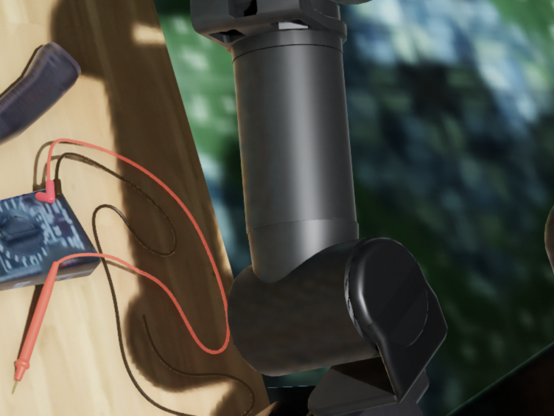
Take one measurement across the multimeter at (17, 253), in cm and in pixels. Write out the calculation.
Actual size ≈ 6.8 cm
Endpoints: (0, 199), (28, 286)
Apparent size = √((28 - 0)² + (286 - 199)²) = 91 px
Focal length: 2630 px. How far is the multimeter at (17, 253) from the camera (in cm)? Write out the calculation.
Depth = focal length · actual size / apparent size = 2630 · 6.8 / 91 = 196.5 cm
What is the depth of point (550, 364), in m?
2.071
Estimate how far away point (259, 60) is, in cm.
177.6
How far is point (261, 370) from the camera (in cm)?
177.5
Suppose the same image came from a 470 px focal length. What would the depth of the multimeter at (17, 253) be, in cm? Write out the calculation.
Depth = focal length · actual size / apparent size = 470 · 6.8 / 91 = 35.1 cm
